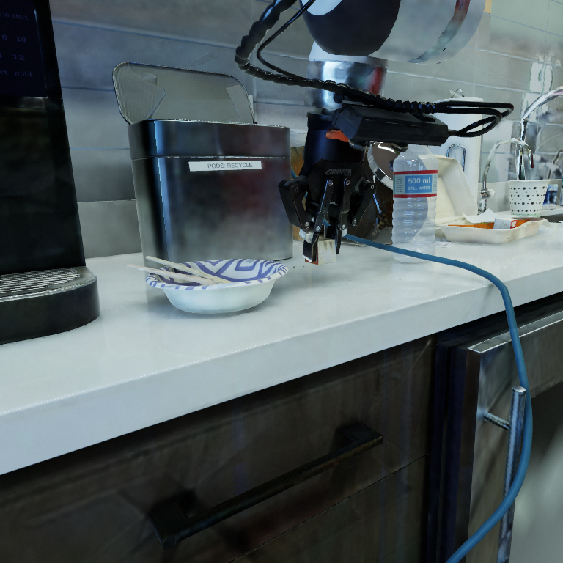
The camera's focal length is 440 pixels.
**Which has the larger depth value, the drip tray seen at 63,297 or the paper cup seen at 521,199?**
the paper cup

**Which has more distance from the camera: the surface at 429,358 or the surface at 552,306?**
the surface at 552,306

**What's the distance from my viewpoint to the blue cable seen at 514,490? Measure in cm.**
~44.3 cm

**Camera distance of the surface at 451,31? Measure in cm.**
~39.1 cm

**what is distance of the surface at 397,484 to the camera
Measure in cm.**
~51.4 cm

